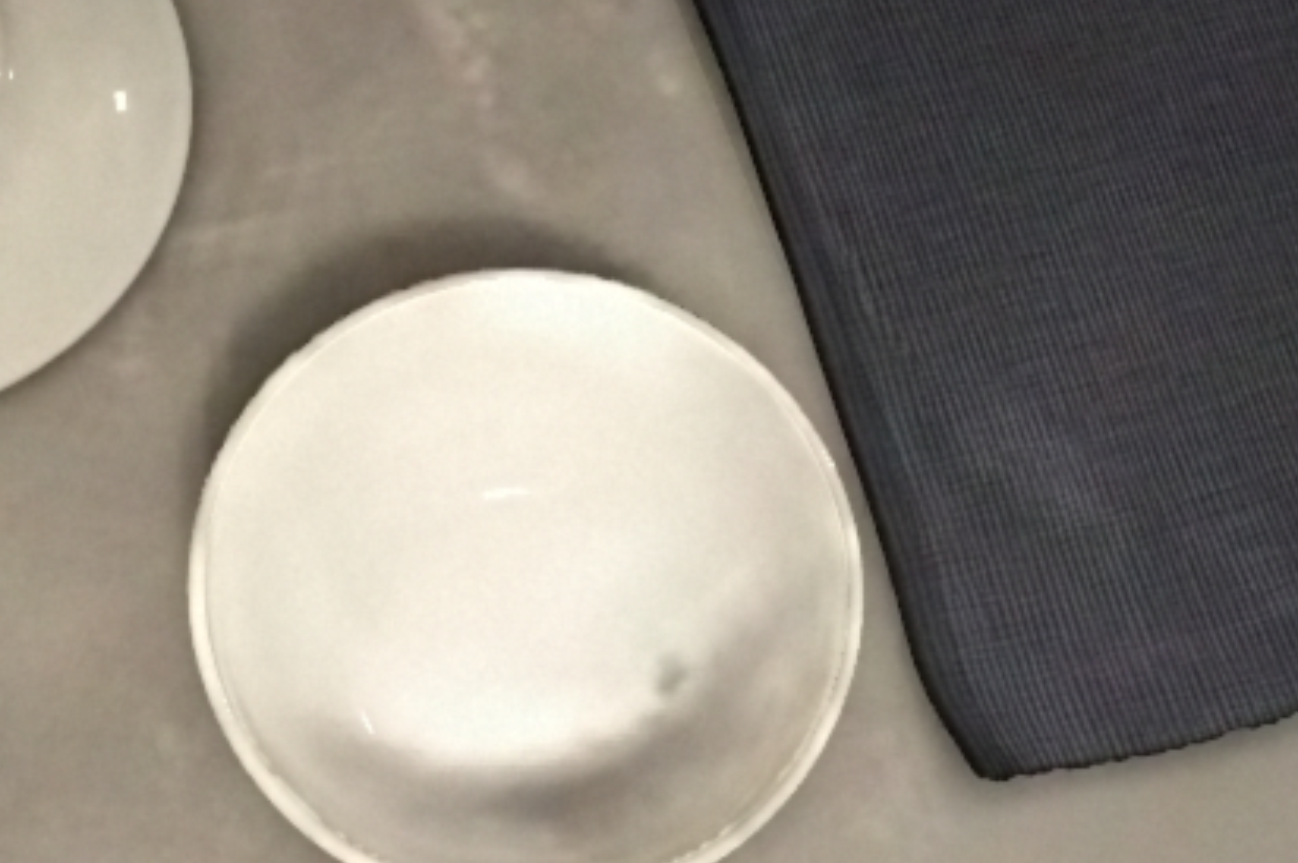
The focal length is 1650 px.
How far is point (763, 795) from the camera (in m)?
0.38
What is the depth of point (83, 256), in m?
0.45
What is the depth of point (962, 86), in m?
0.51
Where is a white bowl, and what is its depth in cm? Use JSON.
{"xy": [559, 568], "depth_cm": 45.1}
